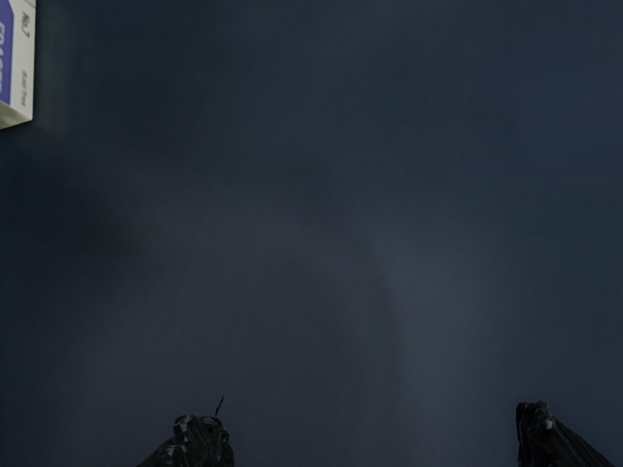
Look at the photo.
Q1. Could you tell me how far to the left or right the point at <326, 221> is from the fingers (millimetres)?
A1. Left by 9 mm.

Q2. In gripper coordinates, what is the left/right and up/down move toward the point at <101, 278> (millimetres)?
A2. Left by 60 mm and down by 16 mm.

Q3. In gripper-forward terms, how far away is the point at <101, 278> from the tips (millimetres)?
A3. 69 mm.

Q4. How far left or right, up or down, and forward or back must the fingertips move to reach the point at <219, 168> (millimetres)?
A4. Left by 34 mm, up by 6 mm and forward by 80 mm.

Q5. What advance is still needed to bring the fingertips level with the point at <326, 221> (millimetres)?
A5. 65 mm.

